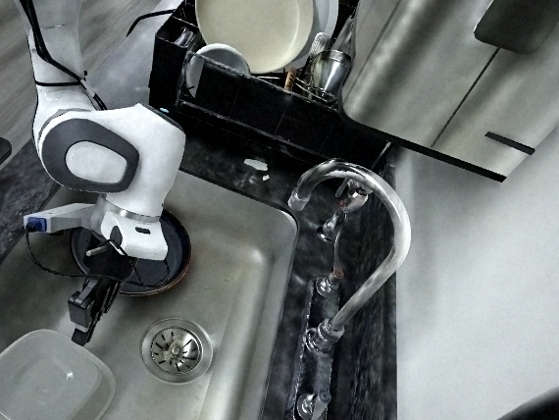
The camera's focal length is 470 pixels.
Can you estimate how wide the sink strainer at (167, 347) actually is? -> Around 82 millimetres
